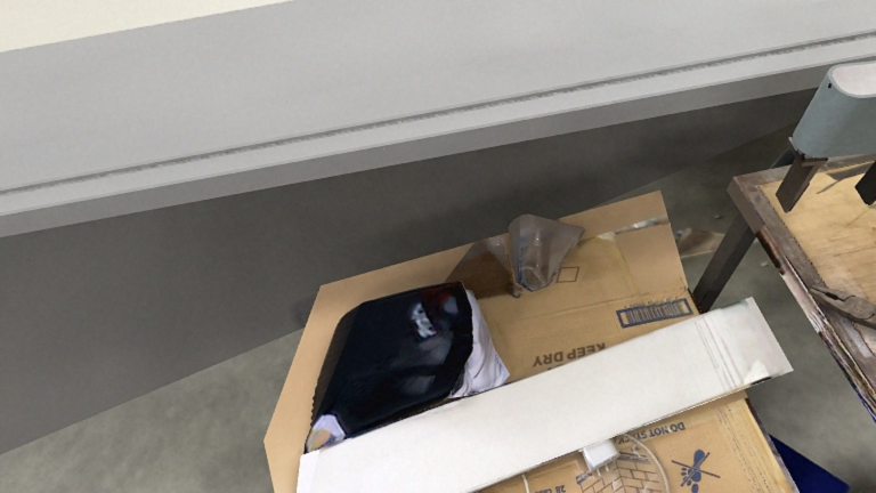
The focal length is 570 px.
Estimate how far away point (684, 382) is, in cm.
85.3
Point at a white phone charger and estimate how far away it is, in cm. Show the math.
Pixel: (600, 457)
Endpoints: (586, 463), (618, 450)
Span in the image = √((618 − 586)² + (463 − 450)²) = 35 px
True span ≈ 5.0 cm
Depth = focal length × true span ÷ span in the image = 570 × 5.0 ÷ 35 = 81.4 cm
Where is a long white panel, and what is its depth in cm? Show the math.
Pixel: (546, 415)
Endpoints: (526, 376), (555, 461)
Span in the image = √((555 − 526)² + (461 − 376)²) = 90 px
True span ≈ 12.8 cm
Depth = focal length × true span ÷ span in the image = 570 × 12.8 ÷ 90 = 81.1 cm
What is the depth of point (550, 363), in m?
0.93
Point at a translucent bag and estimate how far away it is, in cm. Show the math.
Pixel: (530, 263)
Endpoints: (514, 278), (552, 220)
Span in the image = √((552 − 514)² + (278 − 220)²) = 69 px
True span ≈ 12.8 cm
Depth = focal length × true span ÷ span in the image = 570 × 12.8 ÷ 69 = 105.7 cm
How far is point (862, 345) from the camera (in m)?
0.66
